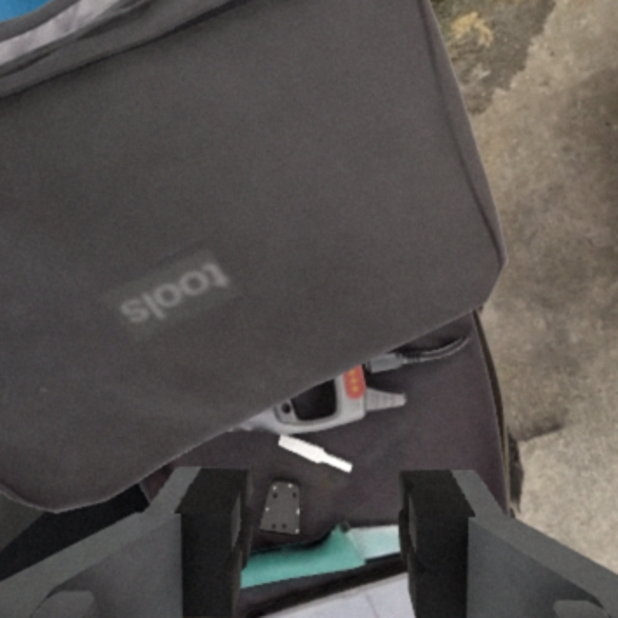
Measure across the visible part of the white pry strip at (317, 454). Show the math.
Physical size ≈ 5.1 cm
Edges: (280, 440), (351, 467)
Size in pixels = √((351 − 280)² + (467 − 440)²) = 76 px
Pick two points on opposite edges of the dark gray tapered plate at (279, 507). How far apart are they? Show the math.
Physical size ≈ 2.6 cm
Edges: (263, 504), (301, 509)
Size in pixels = √((301 − 263)² + (509 − 504)²) = 38 px
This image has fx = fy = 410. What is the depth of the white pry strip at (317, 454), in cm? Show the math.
Depth = focal length × physical size / size in pixels = 410 × 5.1 / 76 = 27.5 cm
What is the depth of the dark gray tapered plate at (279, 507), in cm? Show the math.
Depth = focal length × physical size / size in pixels = 410 × 2.6 / 38 = 28.1 cm
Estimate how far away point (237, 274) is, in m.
0.13
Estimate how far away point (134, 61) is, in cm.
11.3
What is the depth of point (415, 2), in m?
0.13
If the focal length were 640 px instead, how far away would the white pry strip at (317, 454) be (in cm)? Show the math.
Depth = focal length × physical size / size in pixels = 640 × 5.1 / 76 = 42.9 cm
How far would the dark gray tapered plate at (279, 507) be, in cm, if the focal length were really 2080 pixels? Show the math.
Depth = focal length × physical size / size in pixels = 2080 × 2.6 / 38 = 142.3 cm
